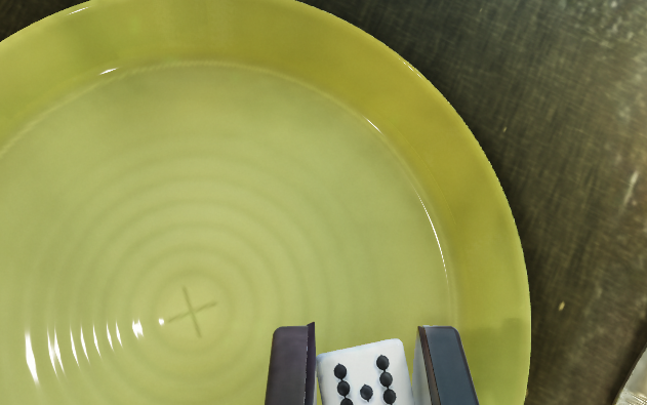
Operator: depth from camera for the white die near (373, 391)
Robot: around 11.5 cm
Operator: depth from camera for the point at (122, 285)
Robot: around 18.9 cm
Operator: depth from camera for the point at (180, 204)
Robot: around 19.4 cm
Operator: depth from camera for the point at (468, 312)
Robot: around 18.5 cm
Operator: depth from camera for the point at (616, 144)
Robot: around 20.2 cm
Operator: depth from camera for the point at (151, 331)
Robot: around 18.6 cm
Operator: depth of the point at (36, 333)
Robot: around 18.8 cm
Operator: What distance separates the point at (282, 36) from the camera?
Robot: around 19.5 cm
